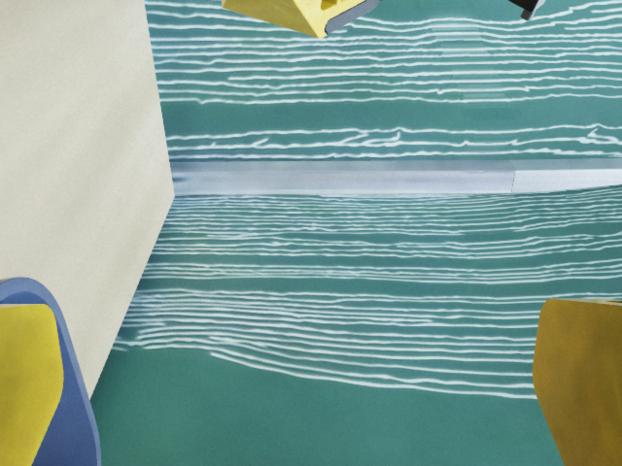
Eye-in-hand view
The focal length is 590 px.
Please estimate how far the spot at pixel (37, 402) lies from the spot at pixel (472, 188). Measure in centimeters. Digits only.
75.5
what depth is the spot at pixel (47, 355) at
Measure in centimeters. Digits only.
8.4
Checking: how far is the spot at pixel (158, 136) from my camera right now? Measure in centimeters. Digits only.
68.7
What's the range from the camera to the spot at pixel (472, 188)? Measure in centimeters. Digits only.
78.8
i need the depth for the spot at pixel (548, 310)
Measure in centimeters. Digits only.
8.4
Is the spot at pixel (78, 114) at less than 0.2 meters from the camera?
Nope.
